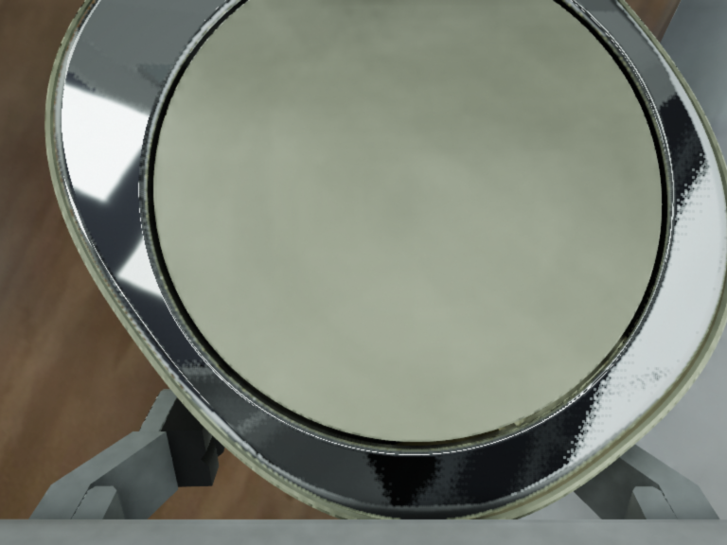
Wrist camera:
* **depth reading for point (537, 437):** 10.4 centimeters.
* **point (72, 85) depth estimate:** 11.7 centimeters.
* **viewer distance to point (505, 66):** 11.6 centimeters.
* **which farther point (673, 100) or point (714, 478):** Point (714, 478).
